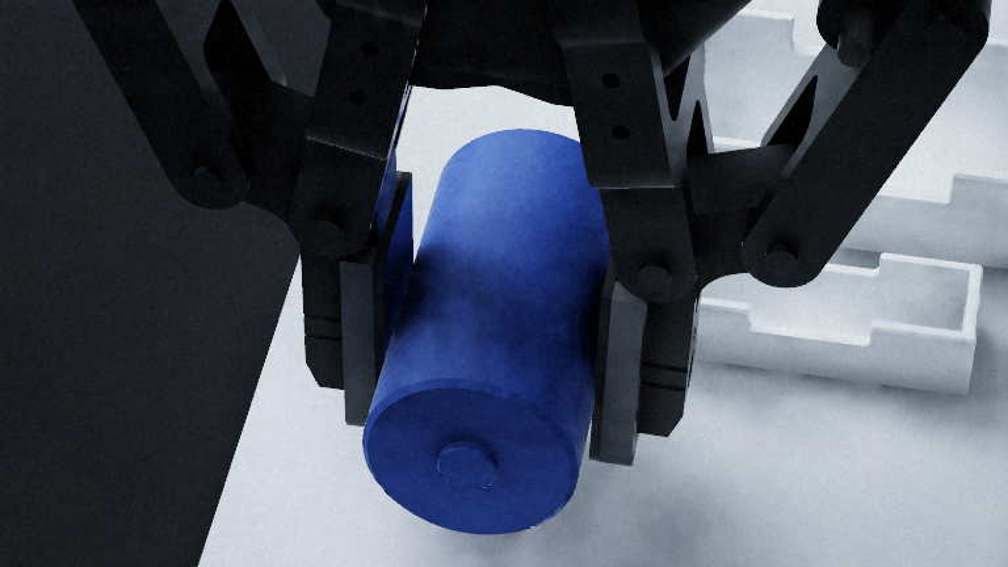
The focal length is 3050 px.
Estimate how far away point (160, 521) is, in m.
0.502
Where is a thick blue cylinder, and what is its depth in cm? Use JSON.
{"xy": [496, 364], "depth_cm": 44.6}
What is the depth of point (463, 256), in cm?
46.5
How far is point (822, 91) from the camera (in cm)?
42.9
